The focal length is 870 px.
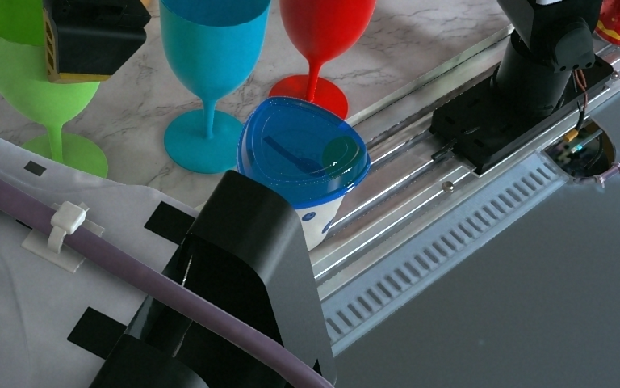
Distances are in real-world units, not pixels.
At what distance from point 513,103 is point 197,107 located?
291 millimetres

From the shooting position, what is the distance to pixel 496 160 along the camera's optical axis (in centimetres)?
79.8

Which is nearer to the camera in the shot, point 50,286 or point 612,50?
point 50,286

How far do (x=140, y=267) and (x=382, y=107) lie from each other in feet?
2.087

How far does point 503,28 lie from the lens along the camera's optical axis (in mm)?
918

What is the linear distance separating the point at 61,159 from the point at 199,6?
0.163 meters

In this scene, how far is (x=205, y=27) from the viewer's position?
611 millimetres

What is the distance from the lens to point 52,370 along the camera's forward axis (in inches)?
8.41

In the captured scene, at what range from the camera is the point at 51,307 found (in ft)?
0.714

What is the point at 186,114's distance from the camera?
0.779 metres

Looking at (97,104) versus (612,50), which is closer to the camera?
(97,104)

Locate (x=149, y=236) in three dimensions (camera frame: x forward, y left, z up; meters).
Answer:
(0.236, 0.044, -0.012)

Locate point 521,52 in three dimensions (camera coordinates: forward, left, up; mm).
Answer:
(770, -187, 126)

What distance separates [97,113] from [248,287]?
0.532 meters

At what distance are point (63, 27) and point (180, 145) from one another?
26.3 cm

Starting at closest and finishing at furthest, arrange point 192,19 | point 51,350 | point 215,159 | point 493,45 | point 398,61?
1. point 51,350
2. point 192,19
3. point 215,159
4. point 398,61
5. point 493,45

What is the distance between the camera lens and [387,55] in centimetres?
86.8

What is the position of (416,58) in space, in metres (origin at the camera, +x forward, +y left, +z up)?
(0.870, -0.106, 0.136)

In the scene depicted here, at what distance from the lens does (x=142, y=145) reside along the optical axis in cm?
75.4

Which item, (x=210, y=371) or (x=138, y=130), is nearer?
(x=210, y=371)

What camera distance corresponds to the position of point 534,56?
0.733 metres

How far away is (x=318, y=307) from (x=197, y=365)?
44 mm

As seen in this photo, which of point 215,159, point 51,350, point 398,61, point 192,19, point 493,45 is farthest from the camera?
point 493,45
